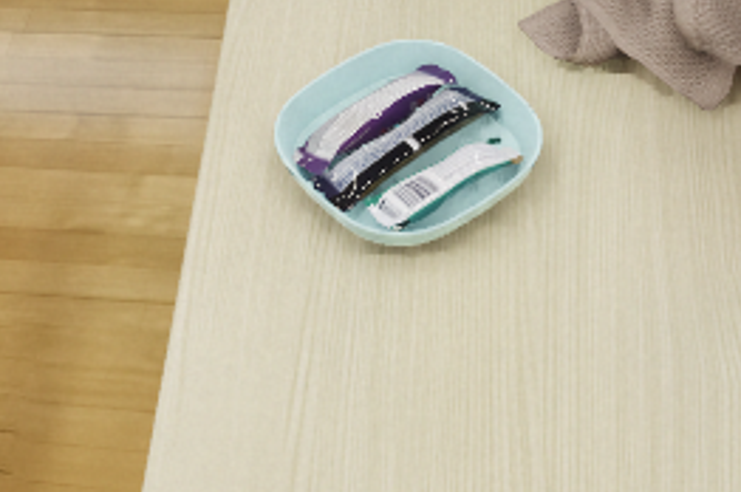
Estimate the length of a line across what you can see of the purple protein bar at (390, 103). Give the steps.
Actual size ≈ 14.2 cm
Endpoints: (300, 164), (443, 68)
Size in the image = √((443 − 300)² + (164 − 68)²) = 172 px
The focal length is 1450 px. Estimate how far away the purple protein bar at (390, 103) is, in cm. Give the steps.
Depth = focal length × actual size ÷ size in the image = 1450 × 14.2 ÷ 172 = 119.7 cm
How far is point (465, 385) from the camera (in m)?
1.014
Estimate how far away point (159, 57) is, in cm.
228.1
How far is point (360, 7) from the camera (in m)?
1.260
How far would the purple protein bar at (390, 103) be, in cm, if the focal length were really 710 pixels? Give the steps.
Depth = focal length × actual size ÷ size in the image = 710 × 14.2 ÷ 172 = 58.6 cm
